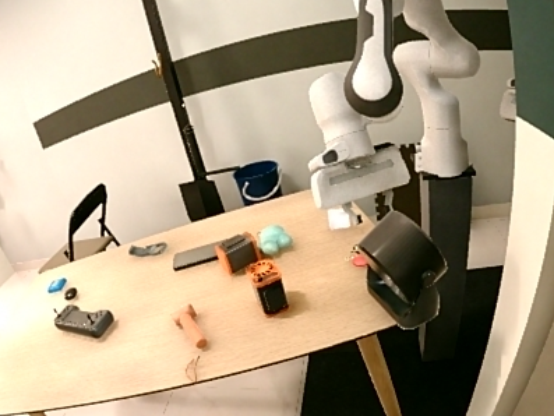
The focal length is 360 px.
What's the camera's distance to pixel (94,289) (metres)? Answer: roughly 0.980 m
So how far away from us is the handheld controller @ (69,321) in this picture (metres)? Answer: roughly 0.785 m
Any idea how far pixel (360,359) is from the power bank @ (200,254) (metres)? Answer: roughly 0.899 m
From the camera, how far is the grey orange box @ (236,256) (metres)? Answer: roughly 0.869 m
